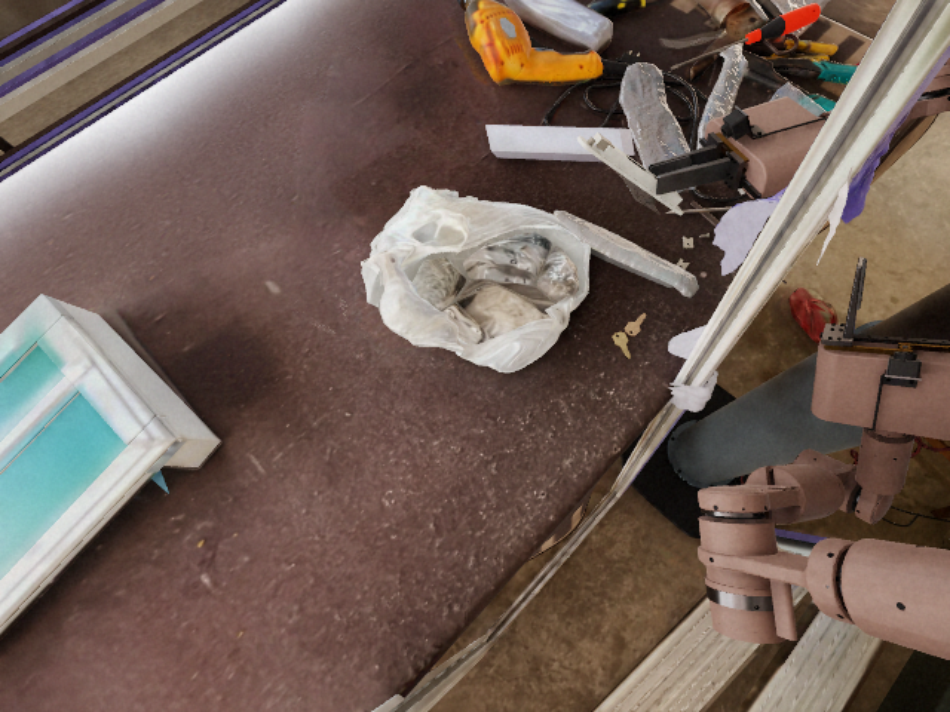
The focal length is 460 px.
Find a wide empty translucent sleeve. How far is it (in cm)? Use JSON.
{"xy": [652, 138], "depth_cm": 79.6}
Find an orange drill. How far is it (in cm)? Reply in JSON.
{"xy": [527, 58], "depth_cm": 84.5}
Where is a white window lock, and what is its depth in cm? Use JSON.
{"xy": [628, 171], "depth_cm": 56.6}
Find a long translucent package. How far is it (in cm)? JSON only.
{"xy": [615, 254], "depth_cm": 71.5}
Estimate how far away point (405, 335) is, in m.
0.64
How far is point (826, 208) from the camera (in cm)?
32.7
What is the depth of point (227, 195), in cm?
83.0
